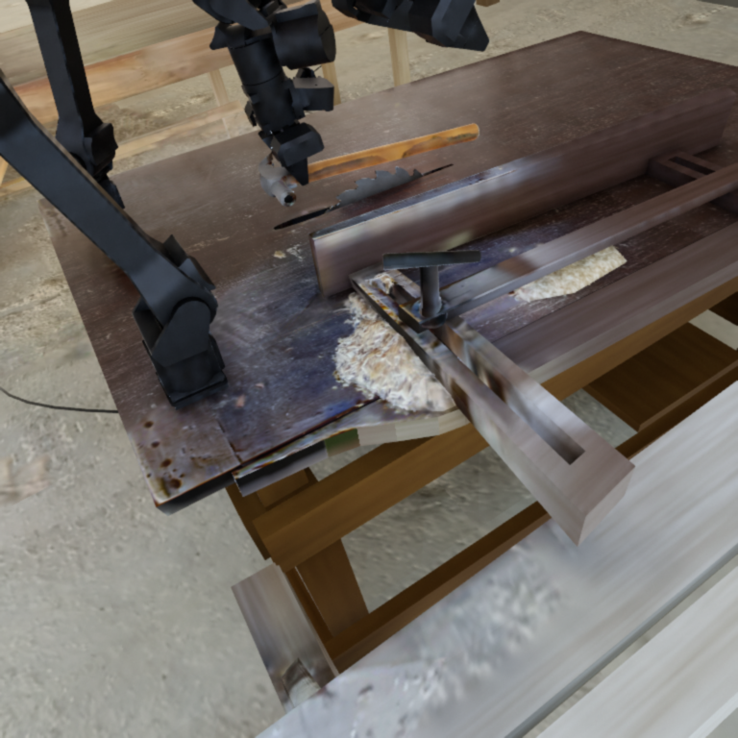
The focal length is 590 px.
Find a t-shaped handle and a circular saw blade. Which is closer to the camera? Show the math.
T-shaped handle: pixel (431, 273), depth ≈ 61.4 cm
Circular saw blade: pixel (404, 177), depth ≈ 97.7 cm
Compare the depths: 61.4 < 97.7
Closer: t-shaped handle
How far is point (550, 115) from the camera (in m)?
1.128
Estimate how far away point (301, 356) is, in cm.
68.5
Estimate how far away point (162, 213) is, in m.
0.983
